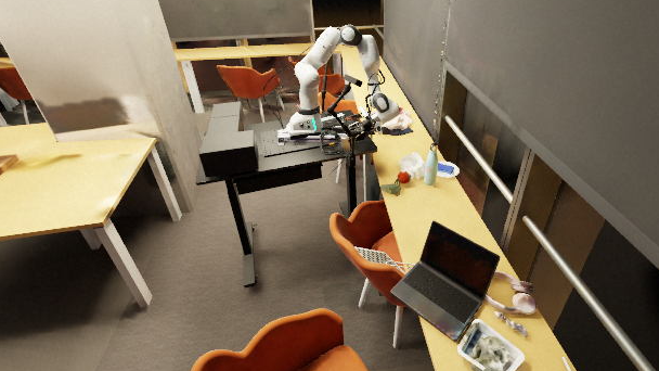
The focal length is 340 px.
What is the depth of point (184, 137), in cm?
296.0
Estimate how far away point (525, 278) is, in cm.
177.0
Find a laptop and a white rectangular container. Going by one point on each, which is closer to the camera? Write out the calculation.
Laptop: pixel (450, 269), depth ≈ 142.5 cm
White rectangular container: pixel (486, 354), depth ≈ 116.1 cm
Depths: 116.1 < 142.5
Closer to the camera: white rectangular container
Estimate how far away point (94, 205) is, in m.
1.896
